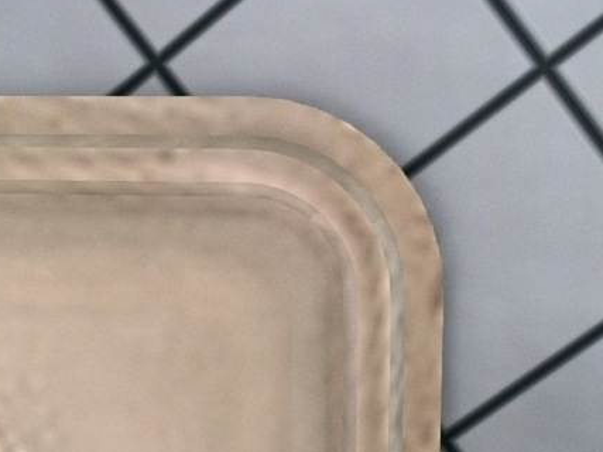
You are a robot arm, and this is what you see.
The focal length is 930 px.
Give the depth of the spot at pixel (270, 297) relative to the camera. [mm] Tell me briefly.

About 141 millimeters.

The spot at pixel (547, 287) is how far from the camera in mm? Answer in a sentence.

Its depth is about 146 millimeters.

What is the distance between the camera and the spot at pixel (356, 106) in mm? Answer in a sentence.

The camera is 147 millimeters from the spot at pixel (356, 106).

